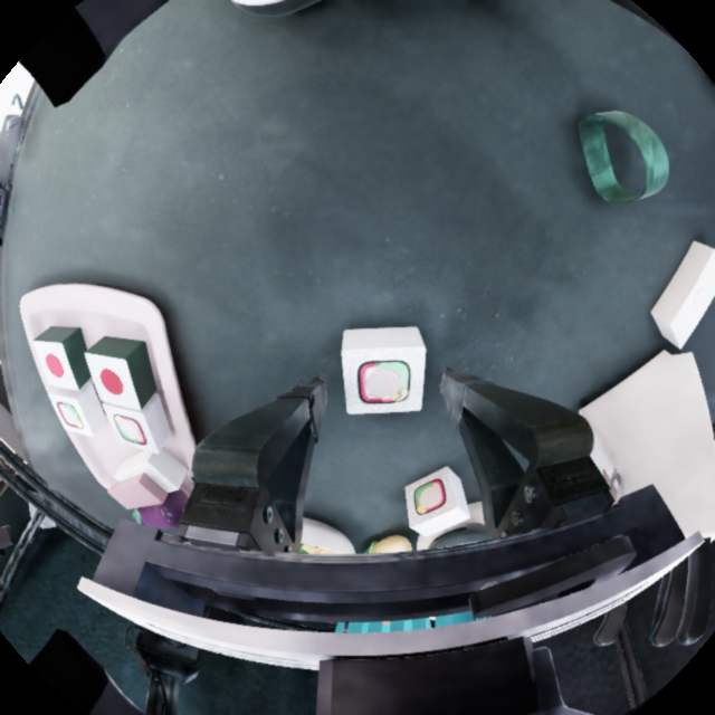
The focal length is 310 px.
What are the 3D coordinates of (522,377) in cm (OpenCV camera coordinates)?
(9.8, 1.2, 16.6)

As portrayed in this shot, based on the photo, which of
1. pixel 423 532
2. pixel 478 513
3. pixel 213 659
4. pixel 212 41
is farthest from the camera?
pixel 213 659

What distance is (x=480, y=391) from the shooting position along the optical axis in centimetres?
10.5

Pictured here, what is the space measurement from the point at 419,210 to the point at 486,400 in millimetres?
84

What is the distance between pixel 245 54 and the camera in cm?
8.2

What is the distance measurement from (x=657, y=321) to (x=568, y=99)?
0.496 feet

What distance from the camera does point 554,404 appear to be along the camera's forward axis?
0.082 metres

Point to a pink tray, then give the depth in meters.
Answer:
(55, 308), 0.129 meters

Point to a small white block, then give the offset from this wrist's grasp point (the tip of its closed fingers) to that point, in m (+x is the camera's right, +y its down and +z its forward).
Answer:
[434, 515], offset (0.038, 0.094, 0.036)

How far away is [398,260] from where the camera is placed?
0.134m

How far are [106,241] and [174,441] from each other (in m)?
0.144

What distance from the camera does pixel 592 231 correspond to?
120 millimetres

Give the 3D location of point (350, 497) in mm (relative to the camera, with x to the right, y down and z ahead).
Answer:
(-6, 109, 224)

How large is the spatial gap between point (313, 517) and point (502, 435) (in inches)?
8.25

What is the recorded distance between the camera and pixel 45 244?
0.118 m

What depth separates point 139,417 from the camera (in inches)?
6.01

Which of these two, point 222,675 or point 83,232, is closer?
point 83,232

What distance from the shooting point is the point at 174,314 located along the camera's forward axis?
0.147 meters

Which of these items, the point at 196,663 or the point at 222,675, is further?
the point at 222,675
